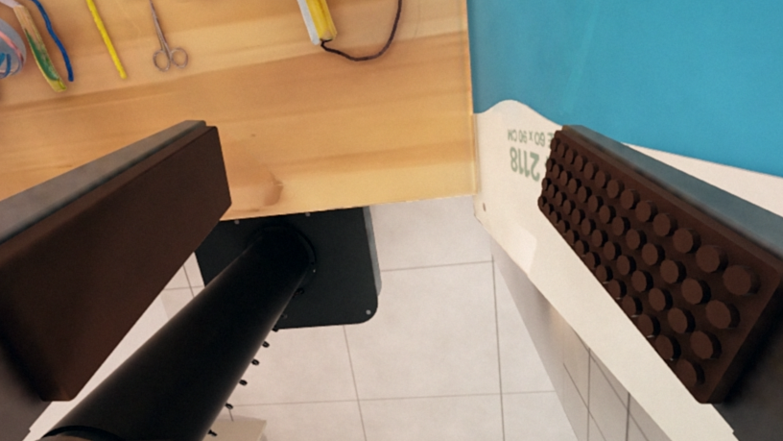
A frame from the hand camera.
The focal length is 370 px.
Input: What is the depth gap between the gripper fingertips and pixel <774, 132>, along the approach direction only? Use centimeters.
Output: Around 3.8 cm.
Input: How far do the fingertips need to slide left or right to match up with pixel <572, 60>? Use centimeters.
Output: Right 13.2 cm.
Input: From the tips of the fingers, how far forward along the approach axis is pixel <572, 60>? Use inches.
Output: Around 7.0 in.
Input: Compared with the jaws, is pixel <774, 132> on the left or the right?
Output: Right.
